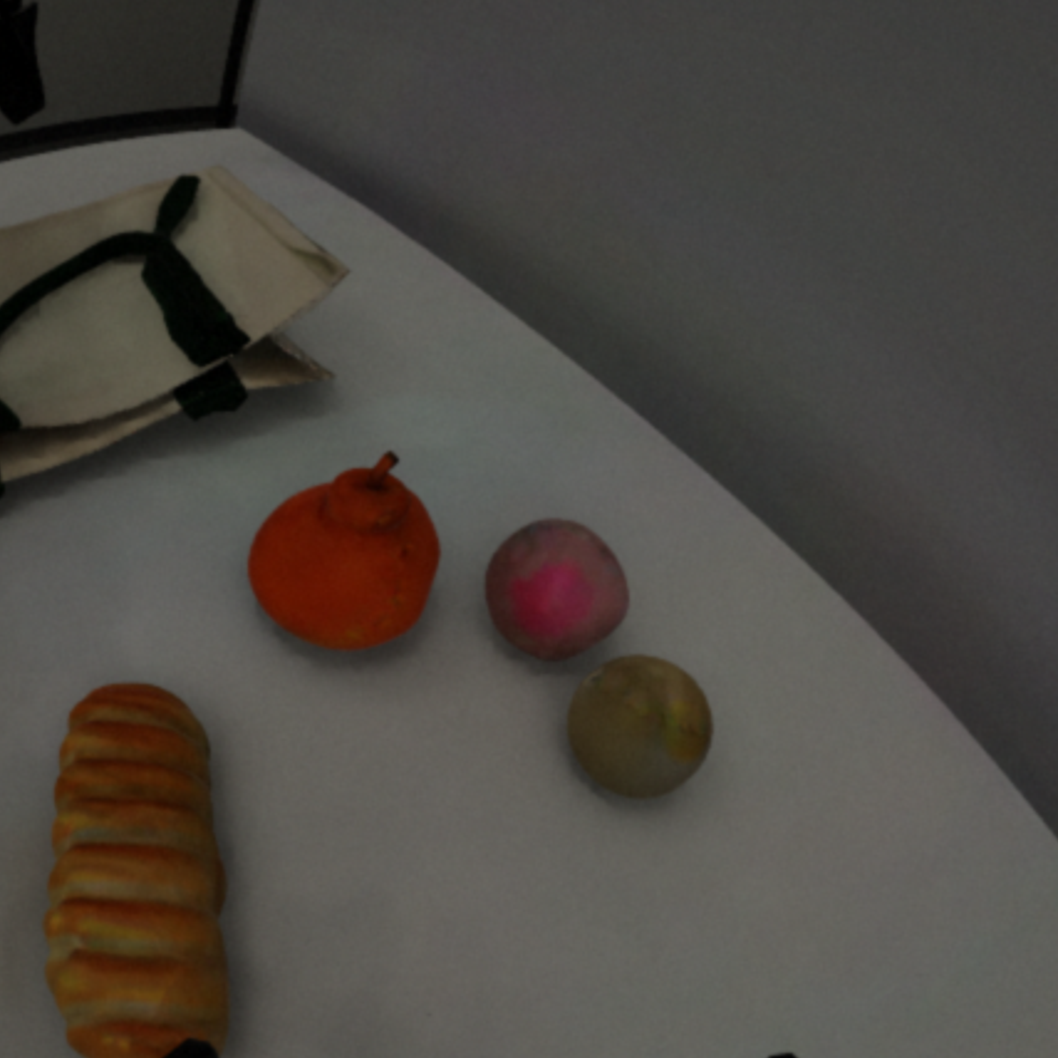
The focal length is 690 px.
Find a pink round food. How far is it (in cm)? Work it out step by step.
Location: (578, 603)
Endpoints: (522, 525), (585, 651)
Apparent size = sqrt((585 - 522)^2 + (651 - 525)^2) = 141 px
Actual size: about 7.0 cm
Distance = focal length * actual size / apparent size = 690 * 7.0 / 141 = 34.3 cm
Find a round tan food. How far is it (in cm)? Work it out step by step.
Location: (620, 714)
Endpoints: (587, 674), (690, 777)
Apparent size = sqrt((690 - 587)^2 + (777 - 674)^2) = 146 px
Actual size: about 6.7 cm
Distance = focal length * actual size / apparent size = 690 * 6.7 / 146 = 31.7 cm
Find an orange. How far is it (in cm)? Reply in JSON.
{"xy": [377, 553], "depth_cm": 28.4}
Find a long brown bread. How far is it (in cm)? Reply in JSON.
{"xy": [157, 965], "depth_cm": 17.4}
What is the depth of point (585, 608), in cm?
31.8
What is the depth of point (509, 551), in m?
0.329
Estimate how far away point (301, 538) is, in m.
0.277
